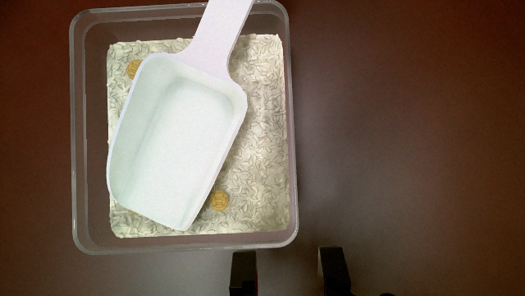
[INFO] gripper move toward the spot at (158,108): left: 6.0cm, up: 2.0cm and forward: 8.9cm
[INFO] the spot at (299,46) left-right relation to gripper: right
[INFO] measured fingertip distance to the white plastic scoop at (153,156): 10.1cm
